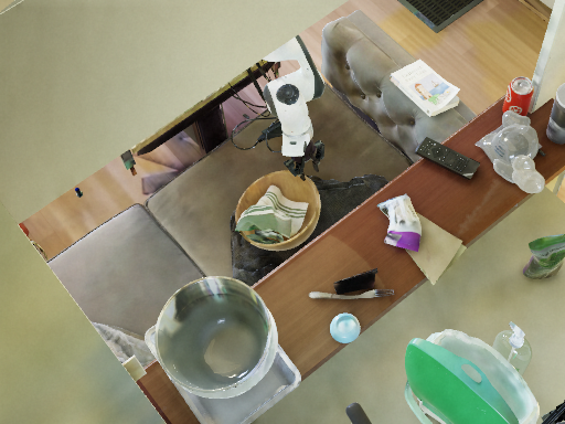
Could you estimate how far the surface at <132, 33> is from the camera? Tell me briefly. About 0.95 metres.
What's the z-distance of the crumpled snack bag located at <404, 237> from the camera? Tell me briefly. The depth is 2.15 metres.
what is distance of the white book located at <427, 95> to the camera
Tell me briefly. 2.76 metres.
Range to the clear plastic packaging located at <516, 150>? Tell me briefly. It's 2.20 metres away.
